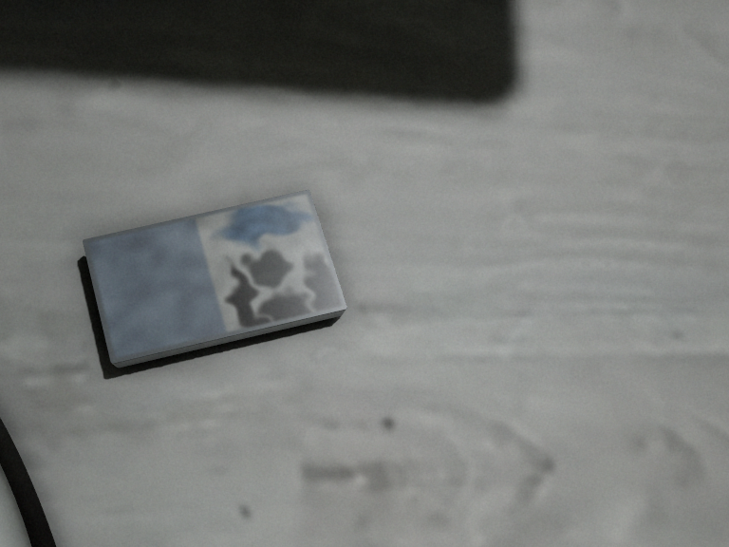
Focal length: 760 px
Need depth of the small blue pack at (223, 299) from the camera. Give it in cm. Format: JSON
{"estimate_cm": 27.7}
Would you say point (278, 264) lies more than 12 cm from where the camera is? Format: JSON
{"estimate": true}
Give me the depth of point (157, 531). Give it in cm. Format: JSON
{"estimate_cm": 26.9}
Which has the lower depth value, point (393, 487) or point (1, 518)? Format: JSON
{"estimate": "point (1, 518)"}
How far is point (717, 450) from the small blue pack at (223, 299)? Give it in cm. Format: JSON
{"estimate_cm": 20.9}
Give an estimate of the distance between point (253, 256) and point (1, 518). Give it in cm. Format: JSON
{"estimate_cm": 11.9}
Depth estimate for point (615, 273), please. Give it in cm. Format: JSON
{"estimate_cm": 32.1}
